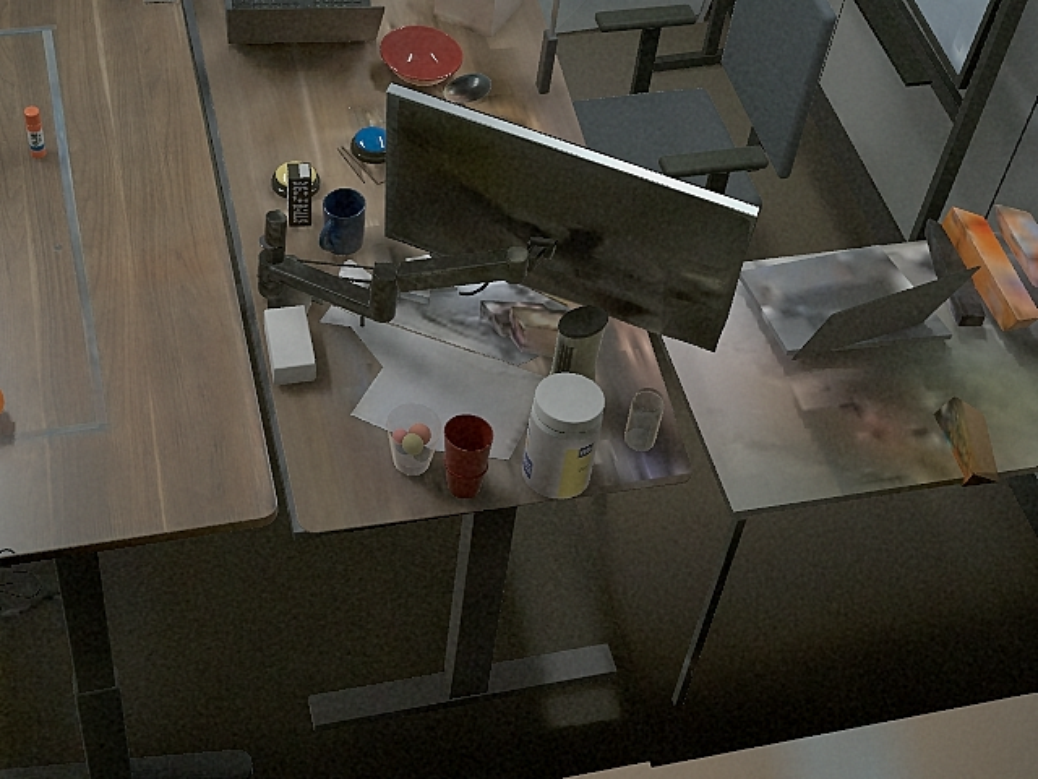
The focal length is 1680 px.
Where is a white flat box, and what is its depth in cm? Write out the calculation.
Position in the image: (294, 361)
Edge pixels: (268, 348), (311, 341)
Size in pixels = √((311 - 268)² + (348 - 341)²) = 44 px
Actual size ≈ 7.6 cm
Distance from the camera = focal length · actual size / size in pixels = 1680 · 7.6 / 44 = 290.2 cm
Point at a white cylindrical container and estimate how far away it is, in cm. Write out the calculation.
Position in the image: (544, 466)
Edge pixels: (527, 429), (598, 441)
Size in pixels = √((598 - 527)² + (441 - 429)²) = 72 px
Actual size ≈ 11.7 cm
Distance from the camera = focal length · actual size / size in pixels = 1680 · 11.7 / 72 = 273.0 cm
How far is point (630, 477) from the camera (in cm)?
286.5
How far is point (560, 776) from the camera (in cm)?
339.6
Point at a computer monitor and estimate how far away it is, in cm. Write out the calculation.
Position in the image: (433, 203)
Edge pixels: (386, 160), (737, 279)
Size in pixels = √((737 - 386)² + (279 - 160)²) = 371 px
Actual size ≈ 62.5 cm
Distance from the camera = focal length · actual size / size in pixels = 1680 · 62.5 / 371 = 283.0 cm
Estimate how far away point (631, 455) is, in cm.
289.7
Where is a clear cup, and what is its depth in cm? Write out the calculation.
Position in the image: (412, 416)
Edge pixels: (413, 402), (413, 475)
Size in pixels = 475 - 402 = 73 px
Actual size ≈ 12.2 cm
Distance from the camera = focal length · actual size / size in pixels = 1680 · 12.2 / 73 = 280.8 cm
